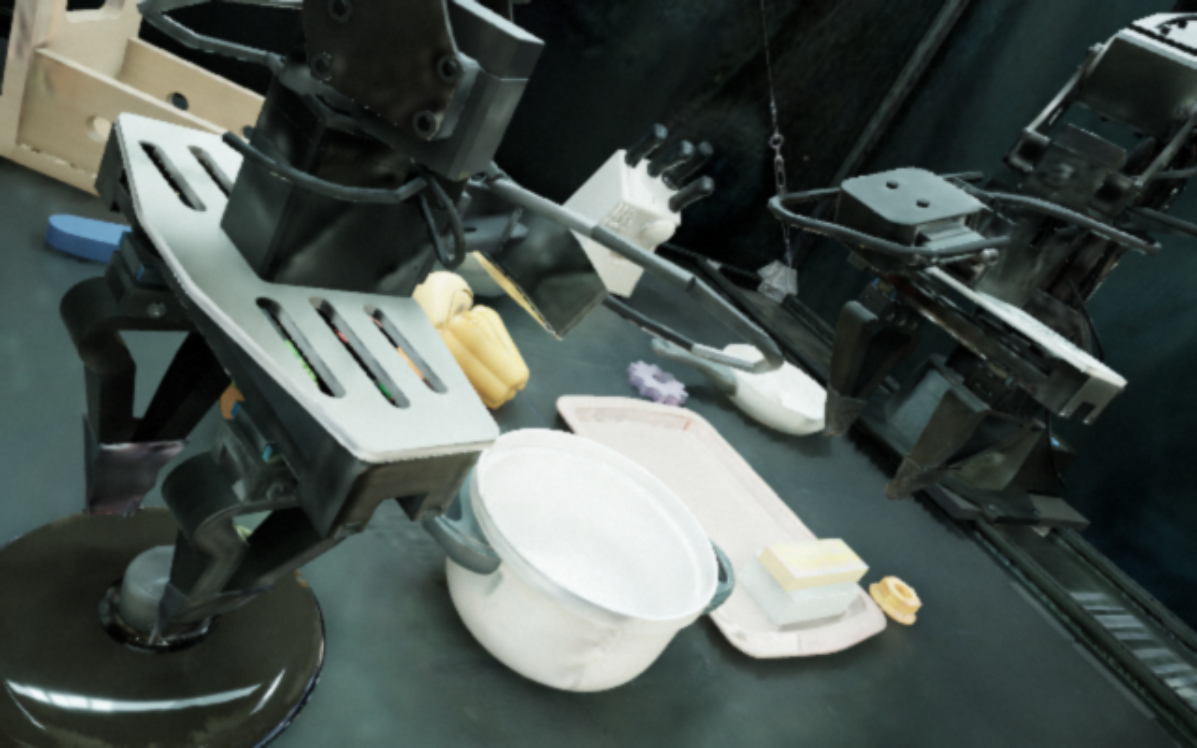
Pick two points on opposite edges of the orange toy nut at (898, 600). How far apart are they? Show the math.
True span ≈ 3.3 cm
Opposite edges: (879, 581), (916, 618)
Apparent span = sqrt((916 - 879)^2 + (618 - 581)^2) = 52 px
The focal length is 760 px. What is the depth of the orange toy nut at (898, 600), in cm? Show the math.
Depth = focal length * true span / apparent span = 760 * 3.3 / 52 = 48.2 cm
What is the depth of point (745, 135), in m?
1.003
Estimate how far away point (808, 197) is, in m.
0.361
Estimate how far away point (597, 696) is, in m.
0.322
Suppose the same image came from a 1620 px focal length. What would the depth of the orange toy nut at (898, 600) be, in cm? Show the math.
Depth = focal length * true span / apparent span = 1620 * 3.3 / 52 = 102.8 cm
